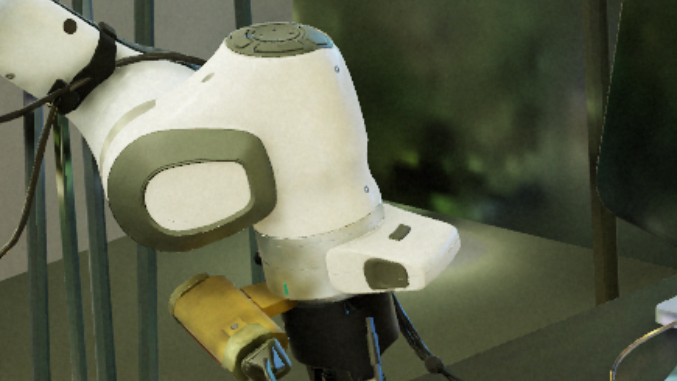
* **more distant of pixel (575, 369) / pixel (189, 201):** pixel (575, 369)
* **pixel (338, 271) distance to camera:** 3.6 metres
* **viewer distance to pixel (313, 235):** 3.6 metres
* **lens-to-pixel (262, 44) distance:** 3.5 metres
* **pixel (380, 325) depth value:** 3.6 metres
* **depth at pixel (171, 304):** 3.6 metres
